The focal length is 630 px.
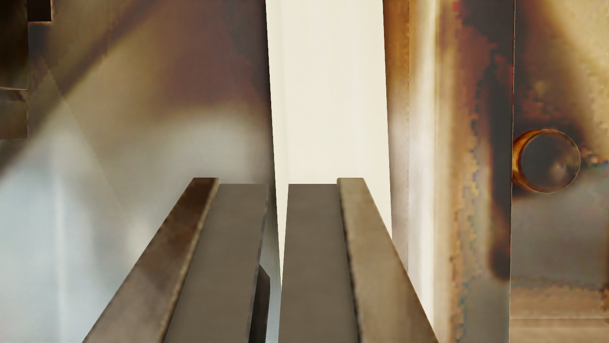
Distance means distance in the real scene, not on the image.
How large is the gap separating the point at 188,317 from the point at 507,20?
78 mm

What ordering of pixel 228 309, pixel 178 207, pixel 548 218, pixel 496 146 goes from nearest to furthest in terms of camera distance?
1. pixel 228 309
2. pixel 178 207
3. pixel 496 146
4. pixel 548 218

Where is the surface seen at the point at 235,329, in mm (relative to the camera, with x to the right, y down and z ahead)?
(-7, 15, 61)

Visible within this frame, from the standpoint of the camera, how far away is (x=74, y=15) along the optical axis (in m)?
0.14

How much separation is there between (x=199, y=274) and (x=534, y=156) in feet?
0.26

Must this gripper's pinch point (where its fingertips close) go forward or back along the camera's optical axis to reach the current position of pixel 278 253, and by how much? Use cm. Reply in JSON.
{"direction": "forward", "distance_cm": 4.4}

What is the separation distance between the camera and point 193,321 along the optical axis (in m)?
0.06

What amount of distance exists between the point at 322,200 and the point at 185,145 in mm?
59

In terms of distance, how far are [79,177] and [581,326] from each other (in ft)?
0.37

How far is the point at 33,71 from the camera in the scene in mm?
140

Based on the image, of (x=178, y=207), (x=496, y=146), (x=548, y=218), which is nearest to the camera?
(x=178, y=207)

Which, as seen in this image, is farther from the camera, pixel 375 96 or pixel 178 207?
pixel 375 96

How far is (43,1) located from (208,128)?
6.0 centimetres

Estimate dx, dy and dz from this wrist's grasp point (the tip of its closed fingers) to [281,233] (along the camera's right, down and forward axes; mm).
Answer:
(-1, 2, 36)

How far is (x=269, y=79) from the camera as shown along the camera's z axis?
14.0 centimetres

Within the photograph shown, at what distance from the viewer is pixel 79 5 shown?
5.47 inches

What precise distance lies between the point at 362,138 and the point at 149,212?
51 mm

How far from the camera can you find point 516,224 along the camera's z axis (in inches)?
5.25

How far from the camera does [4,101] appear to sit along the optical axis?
131mm

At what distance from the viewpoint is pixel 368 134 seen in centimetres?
13.1

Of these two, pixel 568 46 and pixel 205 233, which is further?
pixel 568 46

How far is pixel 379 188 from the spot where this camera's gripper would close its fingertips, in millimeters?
39

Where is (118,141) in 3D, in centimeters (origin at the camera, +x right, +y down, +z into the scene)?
(-4.2, -0.7, 14.1)

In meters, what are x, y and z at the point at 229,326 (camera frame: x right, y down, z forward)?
(-0.007, 0.015, 0.061)

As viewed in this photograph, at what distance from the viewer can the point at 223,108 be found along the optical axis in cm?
14.0

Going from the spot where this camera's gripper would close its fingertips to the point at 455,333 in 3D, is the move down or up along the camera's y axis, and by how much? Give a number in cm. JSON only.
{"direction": "down", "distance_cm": 1.8}

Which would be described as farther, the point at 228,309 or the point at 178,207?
the point at 178,207
